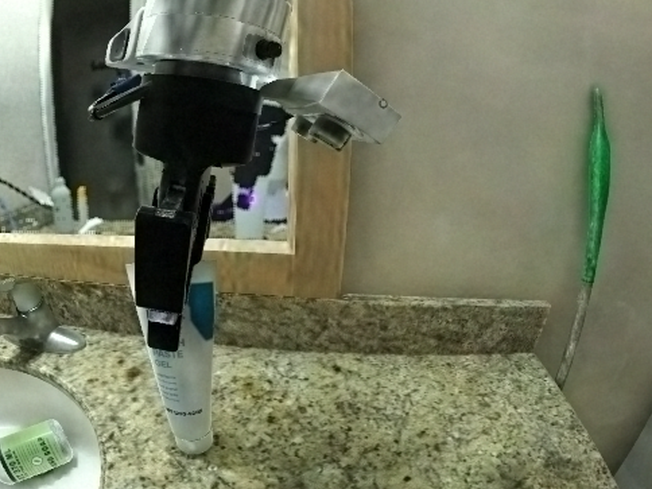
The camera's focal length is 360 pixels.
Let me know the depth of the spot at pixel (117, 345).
About 0.414 metres
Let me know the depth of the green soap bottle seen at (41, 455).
About 0.301 metres
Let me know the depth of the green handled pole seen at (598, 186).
About 0.371 metres
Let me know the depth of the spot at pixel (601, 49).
About 0.347 metres
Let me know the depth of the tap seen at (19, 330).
About 0.328 metres
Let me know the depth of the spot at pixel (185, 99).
About 0.164 metres
